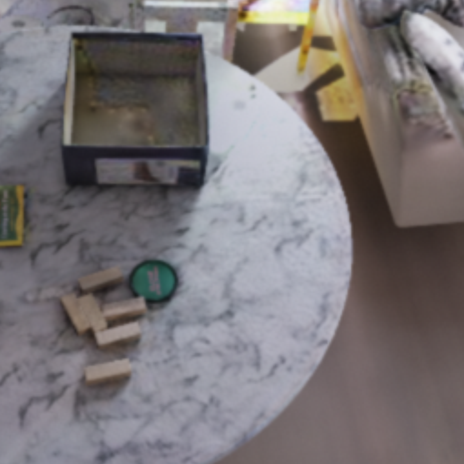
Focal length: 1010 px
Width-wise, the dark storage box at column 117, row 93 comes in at 0.28 meters.
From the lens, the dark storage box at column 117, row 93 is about 2.08 meters away.
